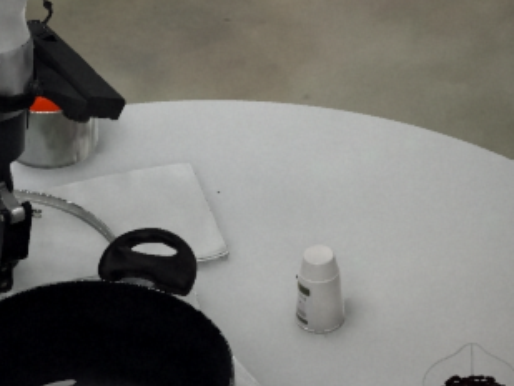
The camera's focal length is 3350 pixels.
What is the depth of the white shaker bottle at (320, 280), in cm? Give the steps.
True span ≈ 7.9 cm
Opposite edges: (320, 244), (320, 334)
Apparent span = 334 - 244 = 90 px
Distance = focal length × true span / apparent span = 3350 × 7.9 / 90 = 294.1 cm
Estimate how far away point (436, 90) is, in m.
4.449
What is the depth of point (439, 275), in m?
2.962
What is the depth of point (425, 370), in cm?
285.4
